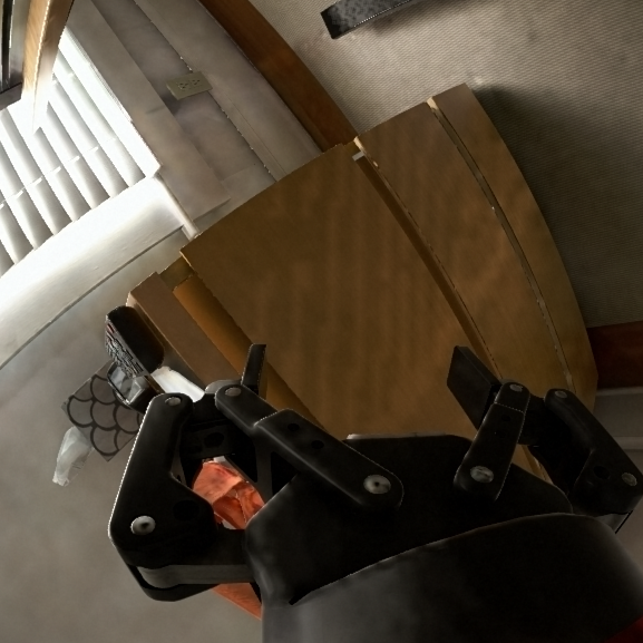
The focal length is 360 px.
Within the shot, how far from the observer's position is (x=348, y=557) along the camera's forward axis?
60 millimetres

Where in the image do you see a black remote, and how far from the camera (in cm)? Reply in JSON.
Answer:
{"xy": [119, 332], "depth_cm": 20.0}

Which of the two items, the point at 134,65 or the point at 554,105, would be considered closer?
the point at 554,105

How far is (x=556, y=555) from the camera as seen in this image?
0.032 meters

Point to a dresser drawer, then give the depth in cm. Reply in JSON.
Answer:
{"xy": [457, 225], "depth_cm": 42.6}

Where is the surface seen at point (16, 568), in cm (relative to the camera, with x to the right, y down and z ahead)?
(-58.5, 46.7, 39.3)

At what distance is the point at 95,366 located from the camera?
57.9 cm

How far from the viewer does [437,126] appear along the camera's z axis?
45.8 centimetres

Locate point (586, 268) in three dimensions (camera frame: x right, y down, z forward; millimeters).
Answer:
(628, -131, 690)

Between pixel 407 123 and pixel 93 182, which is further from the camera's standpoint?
pixel 93 182

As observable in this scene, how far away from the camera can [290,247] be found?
0.281m

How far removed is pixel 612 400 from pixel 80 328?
133.4cm

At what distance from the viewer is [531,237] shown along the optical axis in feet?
1.891

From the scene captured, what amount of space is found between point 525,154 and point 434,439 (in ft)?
2.557

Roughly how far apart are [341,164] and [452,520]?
33.0 centimetres

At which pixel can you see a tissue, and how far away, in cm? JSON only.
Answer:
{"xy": [76, 446], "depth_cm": 44.1}

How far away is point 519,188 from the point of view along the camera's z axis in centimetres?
59.7

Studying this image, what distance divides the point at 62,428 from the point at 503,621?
2.354 feet

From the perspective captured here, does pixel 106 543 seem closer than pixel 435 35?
Yes

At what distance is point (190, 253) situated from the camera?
0.766 ft
